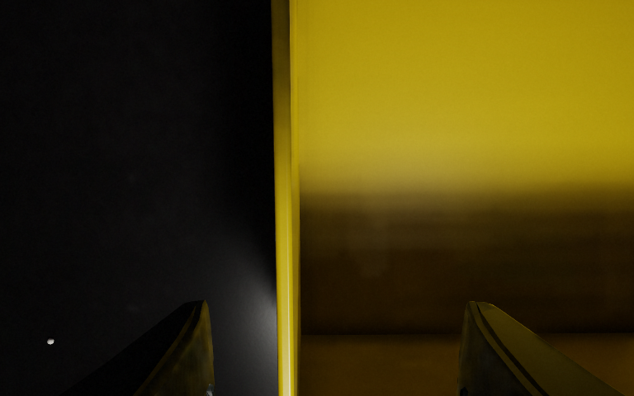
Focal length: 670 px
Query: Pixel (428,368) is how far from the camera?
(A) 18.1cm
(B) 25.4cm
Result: (A)
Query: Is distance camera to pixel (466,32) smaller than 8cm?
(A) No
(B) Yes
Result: (A)
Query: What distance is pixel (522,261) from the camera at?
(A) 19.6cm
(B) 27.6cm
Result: (A)
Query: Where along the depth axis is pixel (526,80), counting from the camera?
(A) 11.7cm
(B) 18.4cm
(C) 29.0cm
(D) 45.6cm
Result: (B)
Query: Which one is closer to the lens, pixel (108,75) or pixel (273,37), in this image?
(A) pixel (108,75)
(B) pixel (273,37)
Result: (B)
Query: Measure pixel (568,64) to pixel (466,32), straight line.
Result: 3.0cm
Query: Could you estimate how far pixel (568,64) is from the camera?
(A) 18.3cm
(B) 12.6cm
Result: (A)
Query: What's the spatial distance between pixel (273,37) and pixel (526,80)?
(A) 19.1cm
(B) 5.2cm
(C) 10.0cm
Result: (C)
